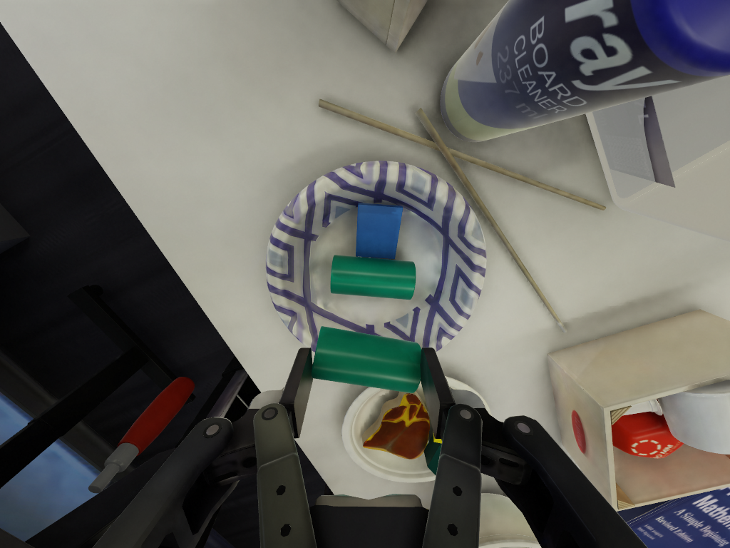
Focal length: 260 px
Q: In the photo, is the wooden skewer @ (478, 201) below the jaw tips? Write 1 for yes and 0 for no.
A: 0.
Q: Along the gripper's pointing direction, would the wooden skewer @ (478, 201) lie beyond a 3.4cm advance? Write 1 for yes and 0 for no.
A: 1
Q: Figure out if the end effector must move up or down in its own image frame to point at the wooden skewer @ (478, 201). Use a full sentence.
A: Seen from the hand camera, aiming at the wooden skewer @ (478, 201) calls for a shift up.
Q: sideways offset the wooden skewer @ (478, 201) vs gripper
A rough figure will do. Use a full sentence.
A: Lining my fingers up with the wooden skewer @ (478, 201) takes a sideways move of 8cm to the right.
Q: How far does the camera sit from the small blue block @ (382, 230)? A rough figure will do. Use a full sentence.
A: The distance from the camera to the small blue block @ (382, 230) comes out to 18cm.
